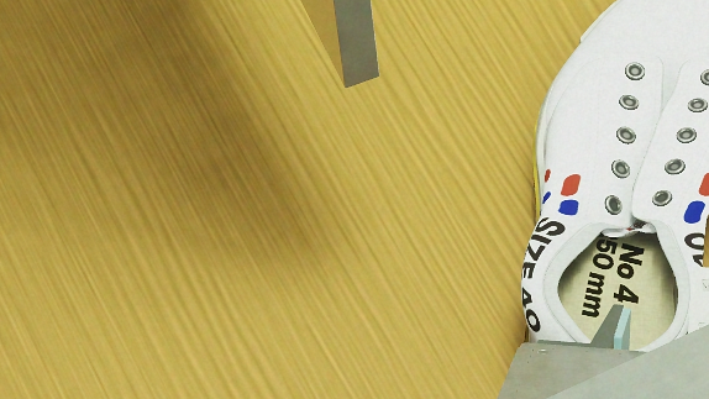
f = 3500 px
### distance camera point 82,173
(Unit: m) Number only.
1.57

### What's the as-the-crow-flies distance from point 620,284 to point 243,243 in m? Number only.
0.17

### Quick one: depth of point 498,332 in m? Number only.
1.50

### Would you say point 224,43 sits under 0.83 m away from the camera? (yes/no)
no

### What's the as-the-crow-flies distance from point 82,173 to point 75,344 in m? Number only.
0.09

